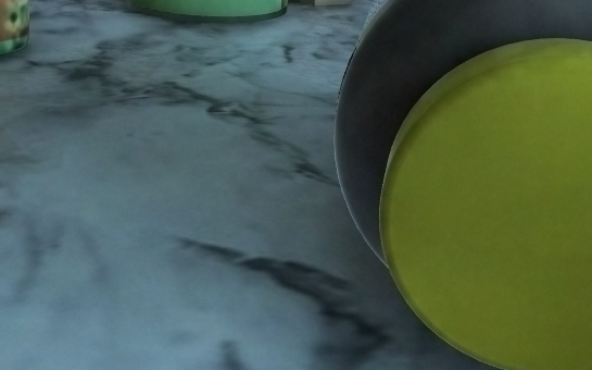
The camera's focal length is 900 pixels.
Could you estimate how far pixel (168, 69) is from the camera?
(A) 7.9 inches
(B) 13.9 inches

B

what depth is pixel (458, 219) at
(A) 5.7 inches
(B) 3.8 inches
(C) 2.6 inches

A

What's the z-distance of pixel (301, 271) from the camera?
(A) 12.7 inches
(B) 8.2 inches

B

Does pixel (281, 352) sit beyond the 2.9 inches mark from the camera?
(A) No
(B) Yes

B

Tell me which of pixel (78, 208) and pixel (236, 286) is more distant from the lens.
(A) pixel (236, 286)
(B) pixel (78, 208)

B

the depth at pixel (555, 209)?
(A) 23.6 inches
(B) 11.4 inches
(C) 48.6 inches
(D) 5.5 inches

D

